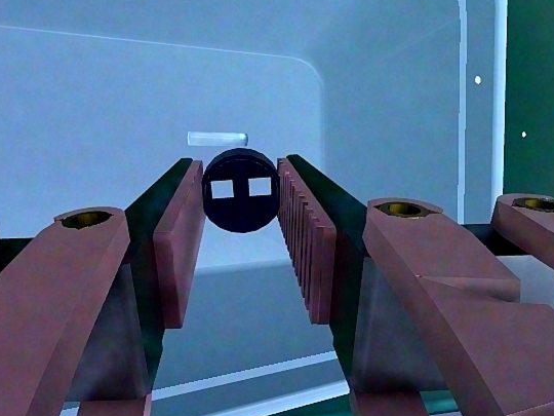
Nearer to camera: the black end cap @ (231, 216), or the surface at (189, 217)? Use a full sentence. Comparing the black end cap @ (231, 216) and the surface at (189, 217), the smaller distance from the camera belongs to the surface at (189, 217).
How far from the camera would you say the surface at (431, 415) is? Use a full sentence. The camera depth at the surface at (431, 415) is 19.3 centimetres.
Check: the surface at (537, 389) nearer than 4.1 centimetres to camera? yes
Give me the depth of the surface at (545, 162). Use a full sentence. The distance between the lens and the surface at (545, 162) is 22.4 centimetres.
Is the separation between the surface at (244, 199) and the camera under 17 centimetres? yes
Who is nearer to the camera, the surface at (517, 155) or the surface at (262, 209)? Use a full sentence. Weighing the surface at (517, 155) against the surface at (262, 209) for camera distance, the nearer is the surface at (262, 209).
